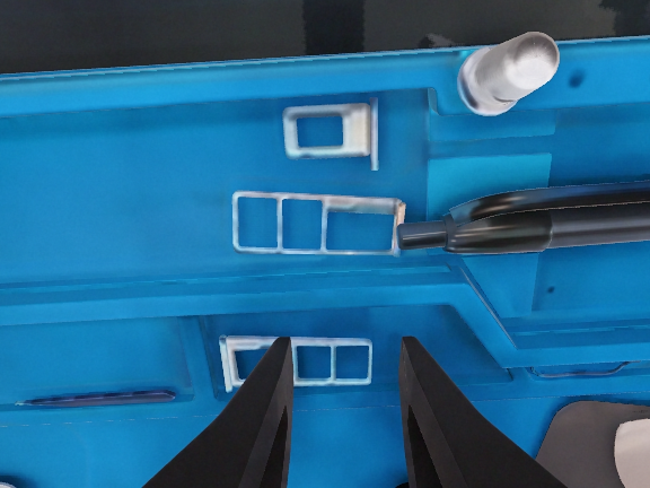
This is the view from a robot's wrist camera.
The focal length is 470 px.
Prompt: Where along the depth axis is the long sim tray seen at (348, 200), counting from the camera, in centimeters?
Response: 10.1 cm

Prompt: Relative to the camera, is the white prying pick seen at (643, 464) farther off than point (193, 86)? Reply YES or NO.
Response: YES

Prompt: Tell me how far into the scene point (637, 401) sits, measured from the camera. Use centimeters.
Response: 12.5 cm

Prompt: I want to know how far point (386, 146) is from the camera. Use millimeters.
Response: 98 mm

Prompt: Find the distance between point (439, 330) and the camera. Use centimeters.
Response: 11.7 cm

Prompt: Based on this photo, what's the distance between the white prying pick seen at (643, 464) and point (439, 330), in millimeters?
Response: 75 mm

